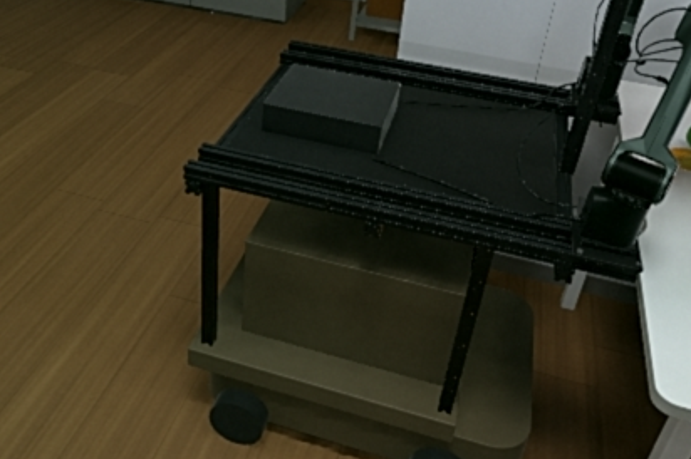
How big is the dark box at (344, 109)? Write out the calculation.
True size ≈ 27.2 cm
Edges: (270, 95), (392, 119)
Apparent size = √((392 − 270)² + (119 − 95)²) = 124 px
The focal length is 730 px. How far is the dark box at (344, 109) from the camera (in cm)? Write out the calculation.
Distance = focal length × true size / apparent size = 730 × 27.2 / 124 = 160.1 cm
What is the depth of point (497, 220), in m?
1.34
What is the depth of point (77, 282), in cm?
229.3
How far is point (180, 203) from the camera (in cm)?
269.2
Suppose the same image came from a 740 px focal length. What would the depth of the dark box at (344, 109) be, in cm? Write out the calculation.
Distance = focal length × true size / apparent size = 740 × 27.2 / 124 = 162.3 cm
